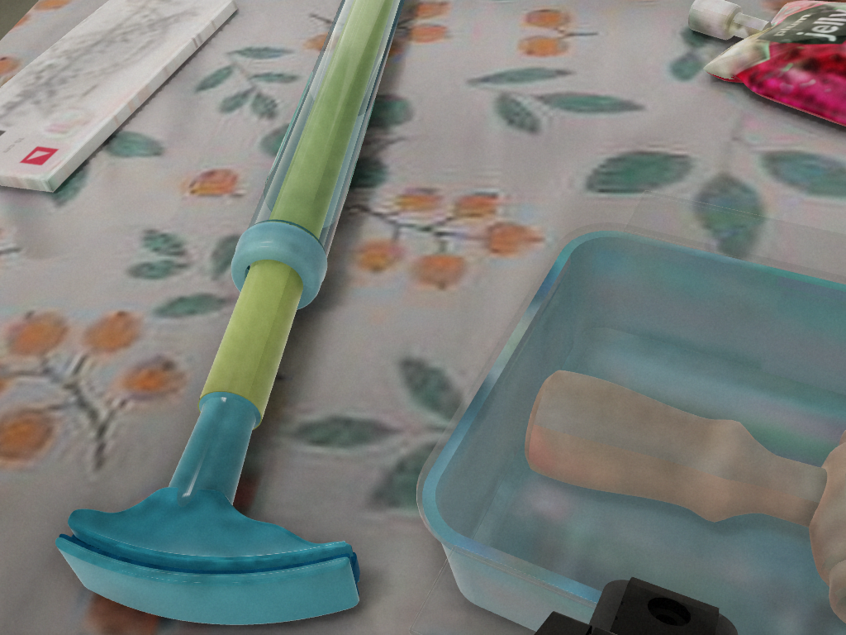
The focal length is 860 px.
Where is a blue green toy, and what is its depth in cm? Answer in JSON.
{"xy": [343, 97], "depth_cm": 35.1}
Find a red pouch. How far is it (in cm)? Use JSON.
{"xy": [788, 64], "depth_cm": 36.8}
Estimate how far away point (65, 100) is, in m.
0.411
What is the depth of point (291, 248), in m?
0.284
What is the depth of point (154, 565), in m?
0.208
